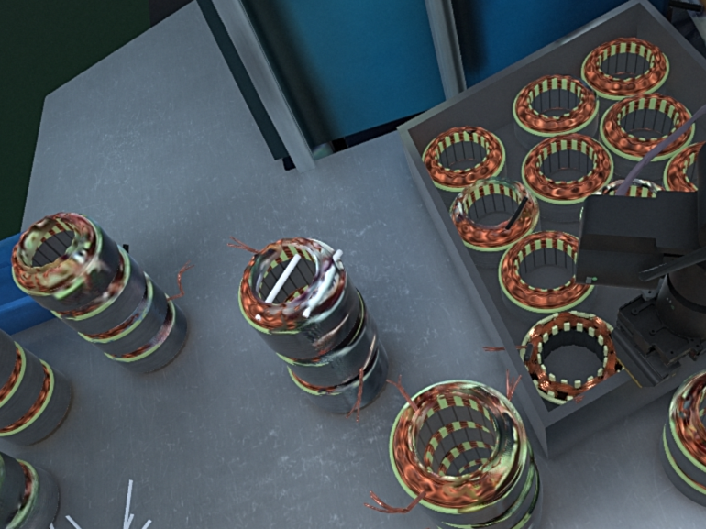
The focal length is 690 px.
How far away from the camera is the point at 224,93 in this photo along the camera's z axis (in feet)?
4.095

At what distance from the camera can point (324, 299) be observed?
662 millimetres

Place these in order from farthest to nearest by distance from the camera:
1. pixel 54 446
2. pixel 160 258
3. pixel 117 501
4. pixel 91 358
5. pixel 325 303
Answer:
1. pixel 160 258
2. pixel 91 358
3. pixel 54 446
4. pixel 117 501
5. pixel 325 303

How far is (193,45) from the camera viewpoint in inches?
53.37

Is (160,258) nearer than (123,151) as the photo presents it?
Yes

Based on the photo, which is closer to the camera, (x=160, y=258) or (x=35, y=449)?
(x=35, y=449)

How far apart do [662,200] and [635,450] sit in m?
0.349

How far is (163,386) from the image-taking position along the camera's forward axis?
3.060 feet

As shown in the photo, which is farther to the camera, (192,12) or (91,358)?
(192,12)

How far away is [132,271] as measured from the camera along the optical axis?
0.848 meters

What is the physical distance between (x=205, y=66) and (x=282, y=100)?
1.337 ft

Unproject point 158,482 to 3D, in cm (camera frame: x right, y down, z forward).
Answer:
(-24.3, 27.2, 85.4)

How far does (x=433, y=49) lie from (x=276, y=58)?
0.728 ft

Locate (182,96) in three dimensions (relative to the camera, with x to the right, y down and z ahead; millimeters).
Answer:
(-311, -305, 1276)

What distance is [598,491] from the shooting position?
0.708 metres

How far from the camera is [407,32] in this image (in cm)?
96.0

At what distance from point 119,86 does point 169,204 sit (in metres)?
0.361

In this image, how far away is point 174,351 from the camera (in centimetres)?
94.3

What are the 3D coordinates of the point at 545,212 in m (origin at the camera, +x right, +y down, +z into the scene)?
(0.246, -0.067, 0.879)

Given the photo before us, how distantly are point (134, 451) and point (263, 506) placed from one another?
203 millimetres

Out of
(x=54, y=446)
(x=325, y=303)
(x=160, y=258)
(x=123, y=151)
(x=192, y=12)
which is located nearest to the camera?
(x=325, y=303)

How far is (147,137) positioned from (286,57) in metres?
0.391

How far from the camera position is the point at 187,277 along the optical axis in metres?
1.030
